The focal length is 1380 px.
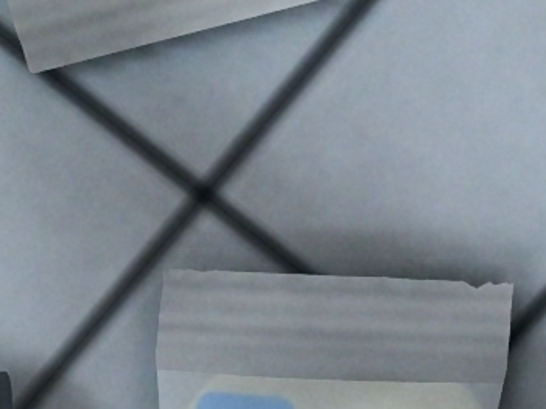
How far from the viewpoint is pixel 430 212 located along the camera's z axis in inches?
6.13

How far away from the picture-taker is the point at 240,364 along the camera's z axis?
0.157m

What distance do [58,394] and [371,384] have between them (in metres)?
0.037

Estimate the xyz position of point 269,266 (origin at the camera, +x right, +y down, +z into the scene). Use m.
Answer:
(0.000, 0.007, 0.158)

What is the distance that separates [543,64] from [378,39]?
0.018 m

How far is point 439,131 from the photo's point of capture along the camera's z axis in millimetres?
153

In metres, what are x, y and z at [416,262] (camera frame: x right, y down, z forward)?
(0.016, 0.007, 0.157)

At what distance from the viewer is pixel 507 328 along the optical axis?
15.4cm

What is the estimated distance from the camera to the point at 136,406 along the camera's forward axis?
163mm

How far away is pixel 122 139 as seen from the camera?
155 millimetres

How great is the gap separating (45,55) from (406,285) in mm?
47

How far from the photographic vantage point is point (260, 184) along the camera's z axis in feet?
0.511

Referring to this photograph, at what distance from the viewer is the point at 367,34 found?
15.1 centimetres

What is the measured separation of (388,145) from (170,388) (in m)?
0.037

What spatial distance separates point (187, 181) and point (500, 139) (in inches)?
1.39

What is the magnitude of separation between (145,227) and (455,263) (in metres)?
0.036

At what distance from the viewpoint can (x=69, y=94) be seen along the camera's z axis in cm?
15.4

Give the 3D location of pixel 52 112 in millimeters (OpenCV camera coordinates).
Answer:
(-25, -10, 155)
